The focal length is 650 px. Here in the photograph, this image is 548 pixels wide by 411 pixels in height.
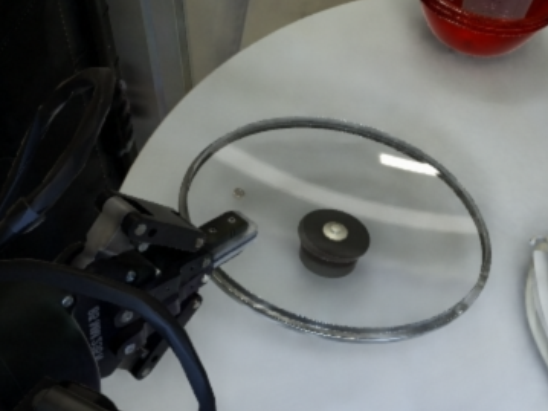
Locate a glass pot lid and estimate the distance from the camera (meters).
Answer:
(419, 231), 0.525 meters

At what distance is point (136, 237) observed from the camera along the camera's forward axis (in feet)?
0.977

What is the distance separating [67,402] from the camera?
0.643ft

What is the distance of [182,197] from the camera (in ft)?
1.600

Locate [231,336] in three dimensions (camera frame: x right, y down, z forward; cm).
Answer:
(-3.3, 10.1, 49.5)

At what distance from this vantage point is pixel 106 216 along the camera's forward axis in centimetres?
30.1

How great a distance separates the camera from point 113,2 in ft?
3.529

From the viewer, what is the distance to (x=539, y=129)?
2.163 feet

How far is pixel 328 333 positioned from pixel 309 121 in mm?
239

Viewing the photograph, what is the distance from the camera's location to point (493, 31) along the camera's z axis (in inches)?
26.43

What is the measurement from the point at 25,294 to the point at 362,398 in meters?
0.268

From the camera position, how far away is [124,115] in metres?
1.023

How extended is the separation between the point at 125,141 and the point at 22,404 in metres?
0.885

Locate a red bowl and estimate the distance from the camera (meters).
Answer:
[454, 34], 0.698 meters

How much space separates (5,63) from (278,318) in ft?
1.541

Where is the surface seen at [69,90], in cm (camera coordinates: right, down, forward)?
(-6.6, -3.7, 22.3)
